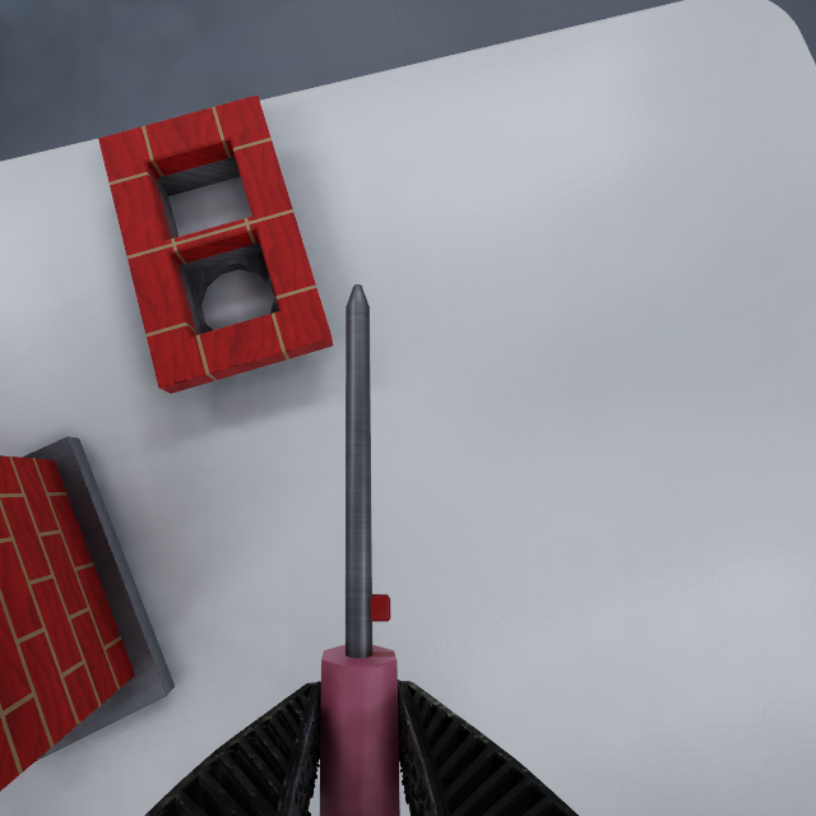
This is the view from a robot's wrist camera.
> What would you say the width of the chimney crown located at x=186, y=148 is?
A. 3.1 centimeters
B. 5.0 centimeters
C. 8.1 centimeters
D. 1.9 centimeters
C
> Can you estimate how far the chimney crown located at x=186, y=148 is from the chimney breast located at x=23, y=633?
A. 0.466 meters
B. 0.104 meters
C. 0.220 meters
C
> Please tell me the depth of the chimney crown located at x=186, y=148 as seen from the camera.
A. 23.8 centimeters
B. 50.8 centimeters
A
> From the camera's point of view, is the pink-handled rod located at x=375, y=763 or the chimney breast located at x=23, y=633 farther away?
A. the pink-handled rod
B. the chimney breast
B
